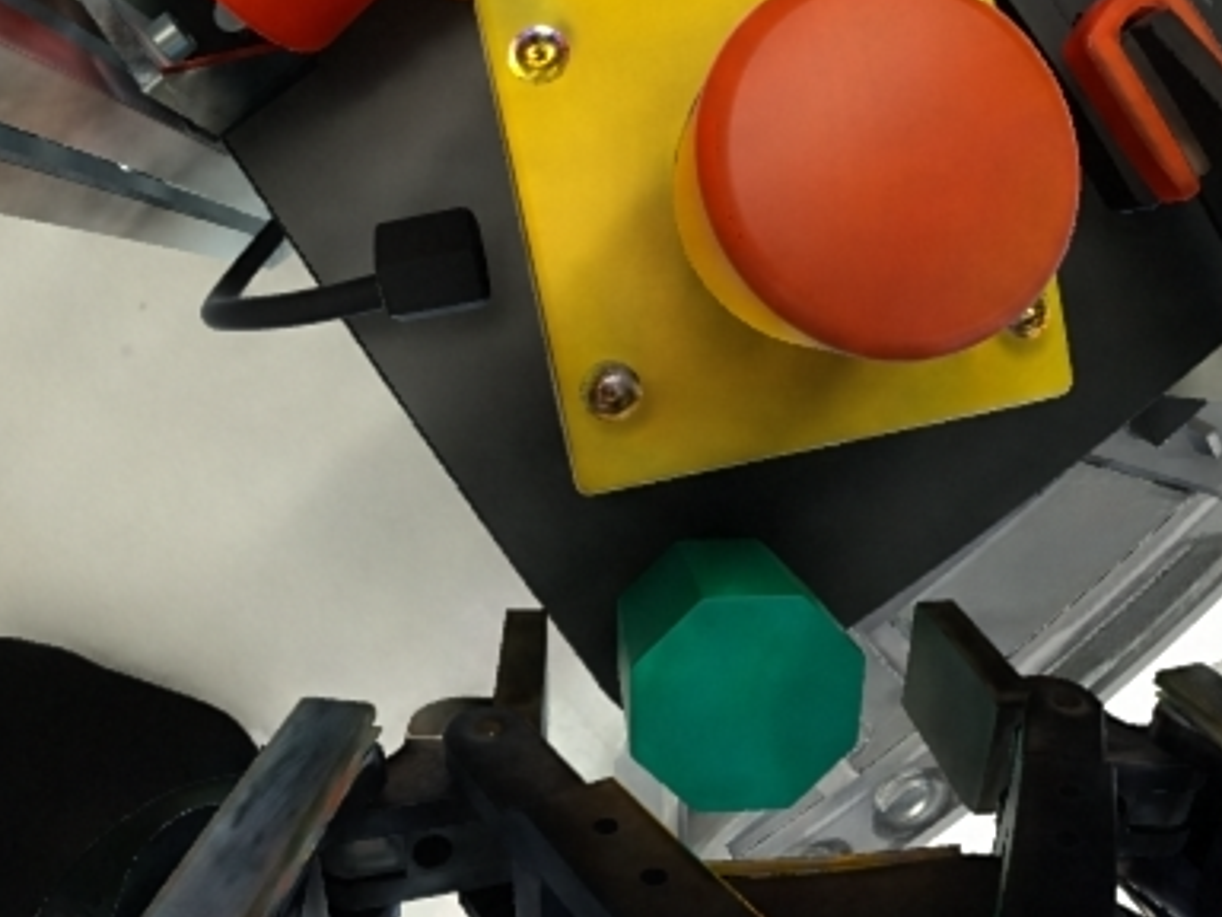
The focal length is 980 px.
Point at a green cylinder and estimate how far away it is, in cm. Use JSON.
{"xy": [698, 635], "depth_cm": 14.7}
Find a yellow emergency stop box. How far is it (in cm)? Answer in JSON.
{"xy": [762, 141], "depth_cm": 7.8}
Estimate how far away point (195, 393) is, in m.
0.898
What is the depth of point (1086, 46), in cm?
15.1
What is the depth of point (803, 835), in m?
0.581
